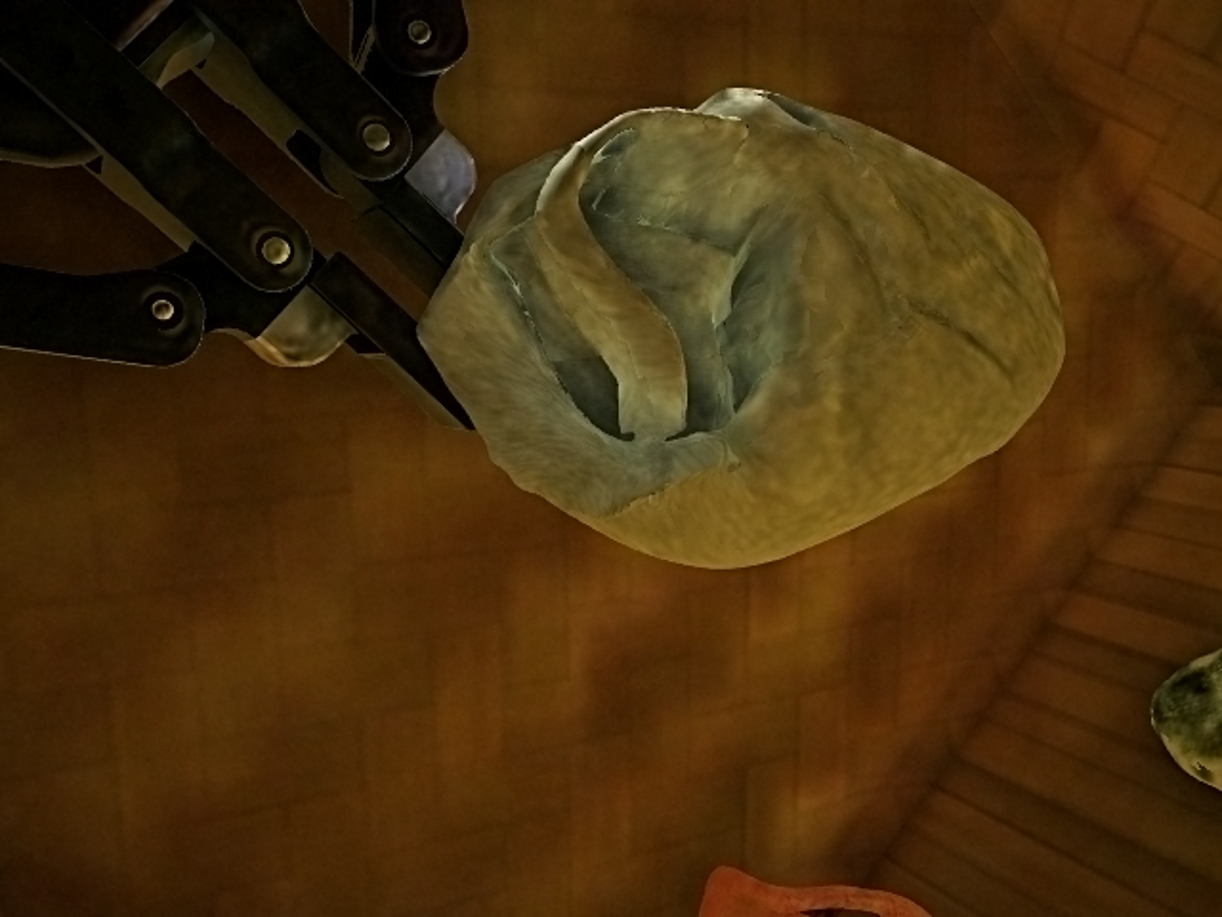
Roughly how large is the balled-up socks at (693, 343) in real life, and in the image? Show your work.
Real size ≈ 8.9 cm
Edge pixels: (487, 449), (992, 191)
Size in pixels = √((992 − 487)² + (449 − 191)²) = 567 px
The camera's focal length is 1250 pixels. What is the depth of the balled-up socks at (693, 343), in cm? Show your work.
Depth = focal length × real size / size in pixels = 1250 × 8.9 / 567 = 19.6 cm
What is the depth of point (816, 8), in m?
0.293
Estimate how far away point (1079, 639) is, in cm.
34.5
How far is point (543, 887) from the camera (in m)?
0.300
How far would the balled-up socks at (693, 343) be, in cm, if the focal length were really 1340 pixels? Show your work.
Depth = focal length × real size / size in pixels = 1340 × 8.9 / 567 = 21.0 cm
